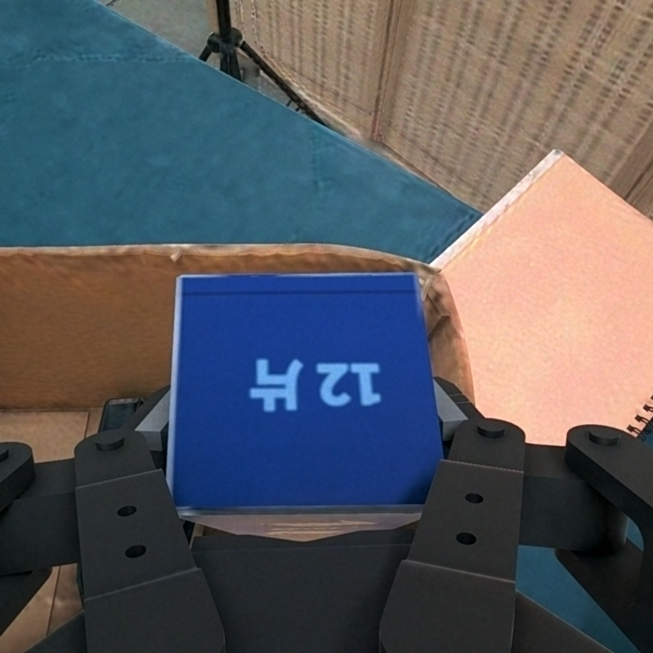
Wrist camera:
In terms of distance to the camera, between the spot at (448, 565) and the black tripod @ (217, 41) the larger belongs to the black tripod @ (217, 41).
In terms of distance to the camera, between the spot at (88, 190) and the spot at (388, 569) the larger belongs to the spot at (88, 190).
In terms of distance to the camera, between the spot at (446, 294) and the spot at (216, 333) the larger belongs to the spot at (446, 294).
